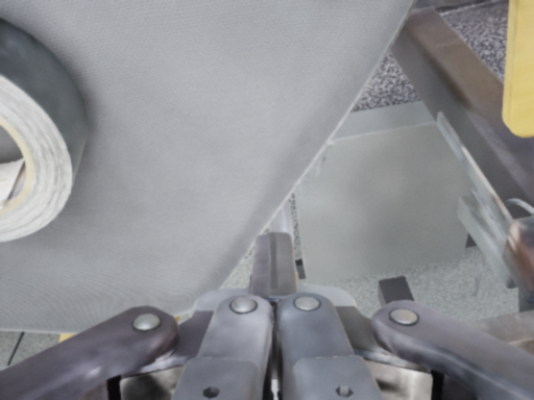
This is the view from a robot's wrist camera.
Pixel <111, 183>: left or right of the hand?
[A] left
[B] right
A
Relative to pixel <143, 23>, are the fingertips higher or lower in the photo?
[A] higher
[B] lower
B
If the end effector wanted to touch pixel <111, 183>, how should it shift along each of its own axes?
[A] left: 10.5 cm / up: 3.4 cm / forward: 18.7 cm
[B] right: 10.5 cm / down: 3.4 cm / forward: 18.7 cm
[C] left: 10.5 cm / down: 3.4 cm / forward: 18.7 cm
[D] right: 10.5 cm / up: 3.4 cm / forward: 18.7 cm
C
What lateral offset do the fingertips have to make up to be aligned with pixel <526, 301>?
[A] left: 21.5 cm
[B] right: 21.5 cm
B
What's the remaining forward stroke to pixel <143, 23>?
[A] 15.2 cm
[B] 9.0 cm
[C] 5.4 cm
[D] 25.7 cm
A
